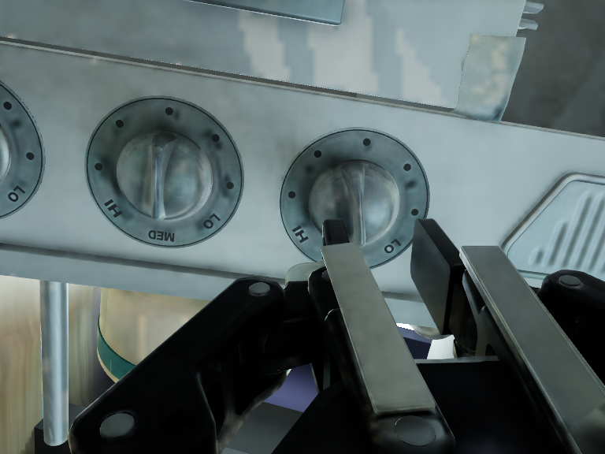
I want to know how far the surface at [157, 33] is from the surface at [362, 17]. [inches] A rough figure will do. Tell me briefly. Best guess: 3 inches.
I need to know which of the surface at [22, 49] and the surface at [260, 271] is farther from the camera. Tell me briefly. Farther: the surface at [260, 271]
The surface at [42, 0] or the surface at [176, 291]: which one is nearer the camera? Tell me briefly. Should be the surface at [42, 0].
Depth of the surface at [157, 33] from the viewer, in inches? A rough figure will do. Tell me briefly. Around 7 inches.
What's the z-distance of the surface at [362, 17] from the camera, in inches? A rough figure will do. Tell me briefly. 7 inches.
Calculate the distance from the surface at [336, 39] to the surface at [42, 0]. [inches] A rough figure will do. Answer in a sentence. They're about 4 inches apart.
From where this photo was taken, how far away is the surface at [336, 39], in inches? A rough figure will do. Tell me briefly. Around 7 inches.
